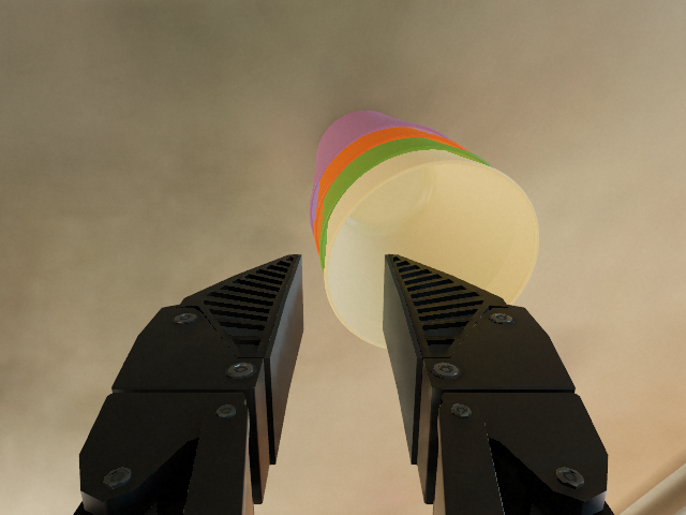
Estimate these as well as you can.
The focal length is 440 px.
How far away from the fingertips is the purple cup @ x=363, y=122? [m] Answer in JSON. Answer: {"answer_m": 0.095}
